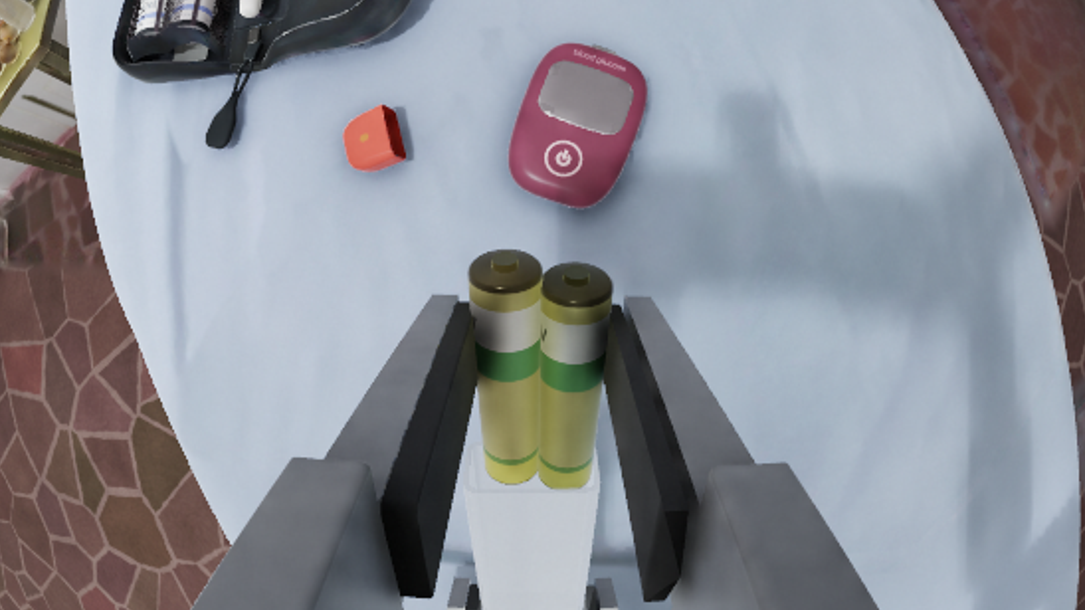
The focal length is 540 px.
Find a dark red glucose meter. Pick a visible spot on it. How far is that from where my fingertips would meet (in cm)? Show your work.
Where the fingertips would meet: at (540, 337), depth ~ 8.3 cm
Dark red glucose meter: at (549, 135), depth ~ 23.2 cm
Ahead = object depth - fingertip depth = 23.2 - 8.3 = 14.9 cm
Right of the fingertips ~ 0.7 cm
Down from the fingertips ~ -8.5 cm
Total distance = sqrt(ahead**2 + right**2 + down**2) = sqrt(14.9**2 + 0.7**2 + (-8.5)**2) = 17.2 cm
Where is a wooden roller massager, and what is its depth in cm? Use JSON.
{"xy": [0, 44], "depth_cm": 40.7}
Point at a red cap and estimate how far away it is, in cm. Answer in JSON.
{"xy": [381, 137], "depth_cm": 23.1}
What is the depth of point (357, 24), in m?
0.22
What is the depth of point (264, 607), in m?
0.03
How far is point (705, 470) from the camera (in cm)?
4.3
